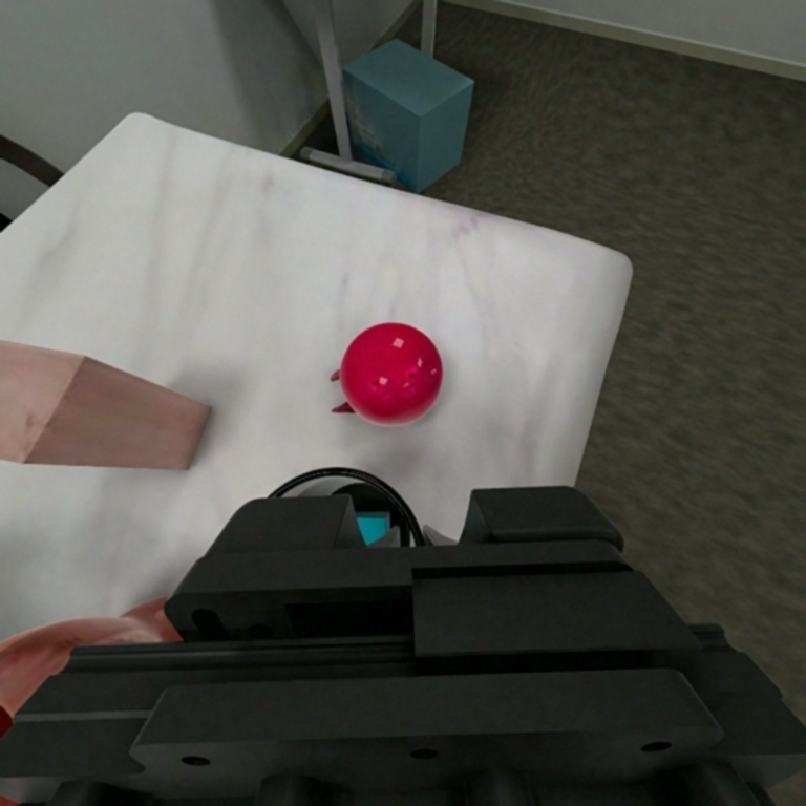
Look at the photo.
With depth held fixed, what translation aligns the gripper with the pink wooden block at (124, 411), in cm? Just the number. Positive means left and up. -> 18.4, 5.1
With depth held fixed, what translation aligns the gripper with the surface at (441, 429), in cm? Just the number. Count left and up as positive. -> -3.1, 0.7
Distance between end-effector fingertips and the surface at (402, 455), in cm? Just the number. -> 8.7
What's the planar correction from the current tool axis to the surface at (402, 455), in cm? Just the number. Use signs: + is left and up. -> 0.4, -1.1
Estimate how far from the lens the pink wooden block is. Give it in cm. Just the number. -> 17.0
